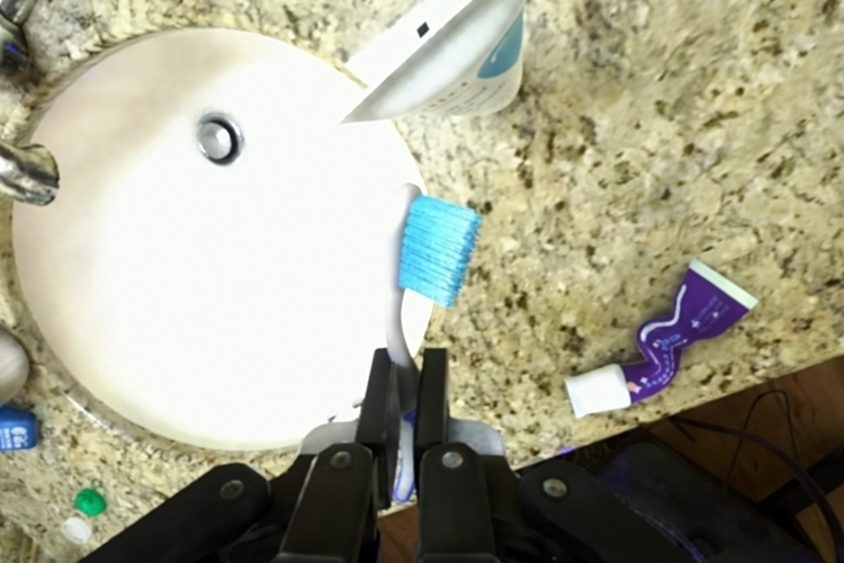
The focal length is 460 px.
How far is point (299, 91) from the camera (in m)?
0.437
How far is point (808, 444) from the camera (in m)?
1.218
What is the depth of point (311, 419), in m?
0.481
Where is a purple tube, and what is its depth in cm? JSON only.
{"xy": [705, 312], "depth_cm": 29.8}
